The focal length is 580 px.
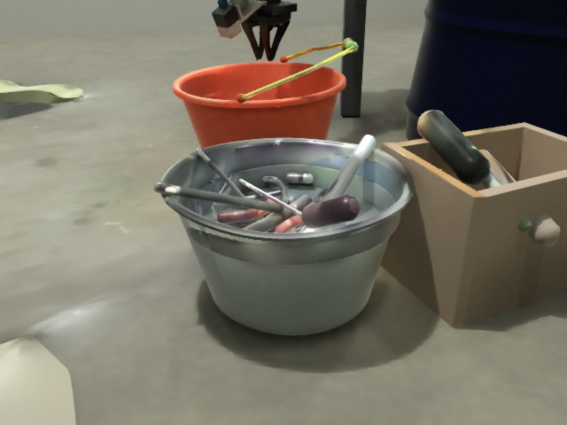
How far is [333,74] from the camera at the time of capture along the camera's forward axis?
1091mm

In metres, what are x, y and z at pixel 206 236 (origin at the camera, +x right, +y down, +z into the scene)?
(-0.083, 0.027, 0.631)

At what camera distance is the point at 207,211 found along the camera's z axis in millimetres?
781

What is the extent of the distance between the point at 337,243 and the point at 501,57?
0.647 m

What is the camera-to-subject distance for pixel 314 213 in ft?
2.041

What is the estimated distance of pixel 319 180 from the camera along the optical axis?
2.757 ft

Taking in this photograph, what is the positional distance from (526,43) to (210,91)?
0.586 meters

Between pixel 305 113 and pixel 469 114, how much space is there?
0.368 metres

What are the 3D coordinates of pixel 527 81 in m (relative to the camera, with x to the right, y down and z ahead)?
(0.439, -0.237, 1.042)

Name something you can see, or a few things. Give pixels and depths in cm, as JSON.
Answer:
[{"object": "screwdriver", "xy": [347, 204], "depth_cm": 59.1}, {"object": "thin dark grey rod", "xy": [222, 176], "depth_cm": 77.5}, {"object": "silver metal bar", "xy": [342, 181], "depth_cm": 73.0}, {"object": "small grey cylinder", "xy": [294, 177], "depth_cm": 82.8}, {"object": "orange bucket", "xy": [243, 117], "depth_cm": 93.0}]

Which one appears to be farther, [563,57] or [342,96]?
[342,96]

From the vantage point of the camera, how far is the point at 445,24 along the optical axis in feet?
3.699

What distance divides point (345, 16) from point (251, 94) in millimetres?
603

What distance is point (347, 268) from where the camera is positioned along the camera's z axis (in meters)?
0.646

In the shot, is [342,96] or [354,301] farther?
[342,96]

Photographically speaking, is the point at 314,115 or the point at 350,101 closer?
the point at 314,115

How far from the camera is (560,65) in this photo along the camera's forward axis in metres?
1.009

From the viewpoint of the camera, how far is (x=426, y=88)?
4.003ft
